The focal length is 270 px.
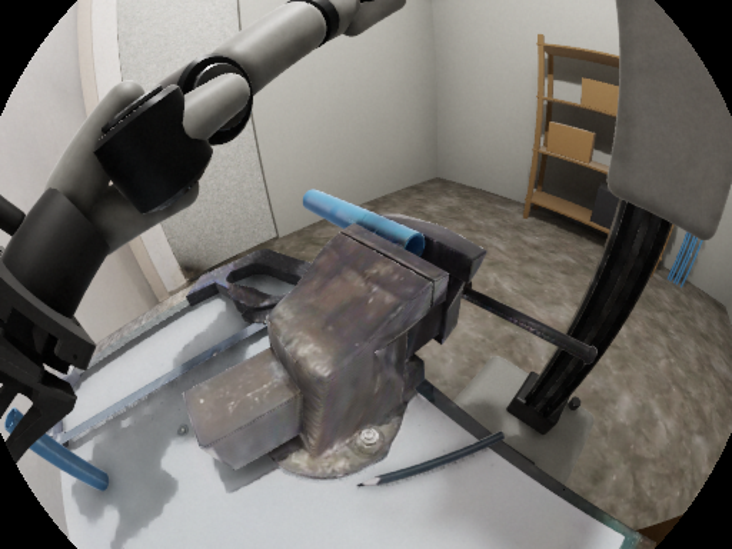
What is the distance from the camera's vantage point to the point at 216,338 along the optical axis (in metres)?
0.267

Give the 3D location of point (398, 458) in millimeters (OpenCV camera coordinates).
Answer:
(23, 130, 163)

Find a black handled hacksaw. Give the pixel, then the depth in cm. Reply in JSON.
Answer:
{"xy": [253, 312], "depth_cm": 27.7}

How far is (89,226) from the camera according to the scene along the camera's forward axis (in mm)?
81

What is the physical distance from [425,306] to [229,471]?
0.189m

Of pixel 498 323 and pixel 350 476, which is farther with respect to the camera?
pixel 498 323

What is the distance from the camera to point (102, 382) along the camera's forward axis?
204 millimetres

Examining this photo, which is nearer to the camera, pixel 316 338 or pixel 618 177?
pixel 316 338

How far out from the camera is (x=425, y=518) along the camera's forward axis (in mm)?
125

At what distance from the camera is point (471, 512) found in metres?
0.122

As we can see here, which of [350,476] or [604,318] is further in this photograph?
[604,318]

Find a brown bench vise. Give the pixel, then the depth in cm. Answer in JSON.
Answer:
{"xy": [358, 363], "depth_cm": 13.2}

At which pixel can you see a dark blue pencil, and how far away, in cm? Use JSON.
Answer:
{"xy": [443, 459], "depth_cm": 15.2}

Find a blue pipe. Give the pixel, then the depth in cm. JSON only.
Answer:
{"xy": [343, 216], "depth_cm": 20.0}

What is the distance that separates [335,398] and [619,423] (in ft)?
4.334

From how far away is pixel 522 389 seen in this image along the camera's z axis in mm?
660

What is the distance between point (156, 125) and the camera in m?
0.084

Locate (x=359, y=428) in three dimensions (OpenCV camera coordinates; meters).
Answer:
(-0.004, 0.107, 0.170)

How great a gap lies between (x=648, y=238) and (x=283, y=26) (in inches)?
21.57

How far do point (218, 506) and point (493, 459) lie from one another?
20.3 cm

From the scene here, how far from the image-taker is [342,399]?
5.38 inches
